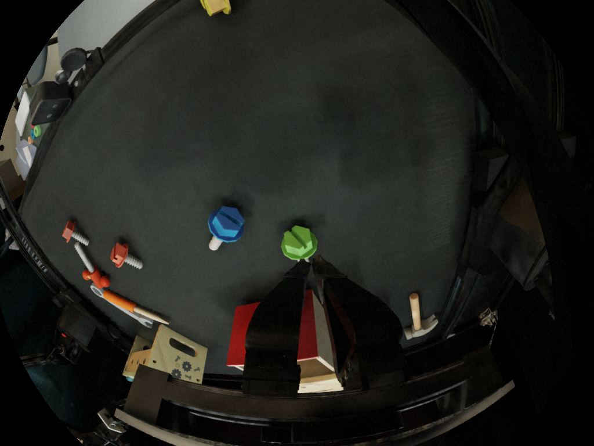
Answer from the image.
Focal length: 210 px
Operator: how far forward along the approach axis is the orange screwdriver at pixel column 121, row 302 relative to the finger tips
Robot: 52mm
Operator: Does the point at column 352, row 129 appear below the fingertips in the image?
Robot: no
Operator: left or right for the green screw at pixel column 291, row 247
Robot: left
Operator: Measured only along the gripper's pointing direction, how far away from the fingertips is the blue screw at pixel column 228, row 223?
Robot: 36mm
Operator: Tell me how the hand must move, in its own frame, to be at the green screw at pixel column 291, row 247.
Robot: left: 14mm, then down: 15mm, then forward: 35mm
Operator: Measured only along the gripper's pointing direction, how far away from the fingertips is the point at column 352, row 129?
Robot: 61mm
